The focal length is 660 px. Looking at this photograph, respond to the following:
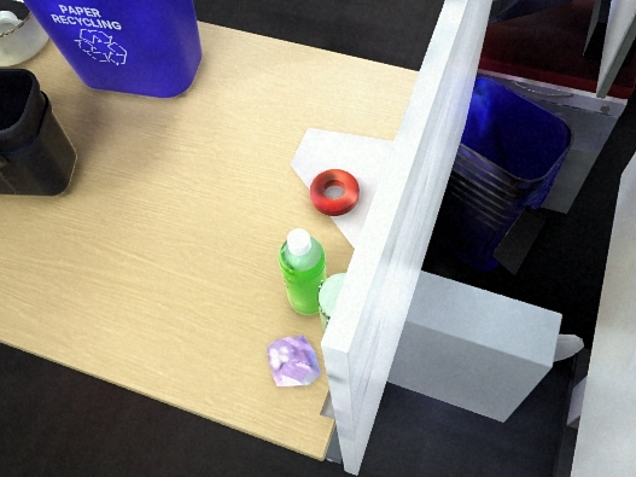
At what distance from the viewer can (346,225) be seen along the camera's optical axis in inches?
44.23

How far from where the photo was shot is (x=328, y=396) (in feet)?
3.260

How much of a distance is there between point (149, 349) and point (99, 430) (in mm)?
825

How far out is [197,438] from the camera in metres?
1.716

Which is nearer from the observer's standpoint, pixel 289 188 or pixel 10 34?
pixel 289 188

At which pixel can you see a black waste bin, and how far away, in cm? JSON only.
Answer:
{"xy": [45, 163], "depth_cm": 109.5}

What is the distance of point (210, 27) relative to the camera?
4.448 ft

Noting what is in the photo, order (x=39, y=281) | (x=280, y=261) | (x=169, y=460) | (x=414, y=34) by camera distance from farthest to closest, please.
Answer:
(x=414, y=34) > (x=169, y=460) > (x=39, y=281) > (x=280, y=261)

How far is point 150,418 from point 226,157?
867 millimetres

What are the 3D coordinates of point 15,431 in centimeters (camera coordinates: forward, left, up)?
(175.6, 79.6, -50.7)

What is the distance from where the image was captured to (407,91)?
4.094 ft

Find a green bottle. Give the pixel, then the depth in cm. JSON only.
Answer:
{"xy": [299, 250], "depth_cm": 88.5}

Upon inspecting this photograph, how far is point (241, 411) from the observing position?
0.995 m

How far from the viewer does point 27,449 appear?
5.684 ft

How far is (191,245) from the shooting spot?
3.699 ft

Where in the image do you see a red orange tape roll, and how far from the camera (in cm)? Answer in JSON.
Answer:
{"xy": [350, 187], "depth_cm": 113.4}

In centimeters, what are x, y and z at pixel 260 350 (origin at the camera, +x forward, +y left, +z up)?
(103.6, 9.0, -17.5)

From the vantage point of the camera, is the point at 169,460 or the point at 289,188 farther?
the point at 169,460

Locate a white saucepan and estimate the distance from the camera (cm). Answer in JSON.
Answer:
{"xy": [34, 41], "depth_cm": 132.3}

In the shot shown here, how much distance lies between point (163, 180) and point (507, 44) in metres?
0.857

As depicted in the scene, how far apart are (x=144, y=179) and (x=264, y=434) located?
50.8cm

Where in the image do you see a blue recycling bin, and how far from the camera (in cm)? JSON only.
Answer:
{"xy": [150, 32], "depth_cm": 109.7}
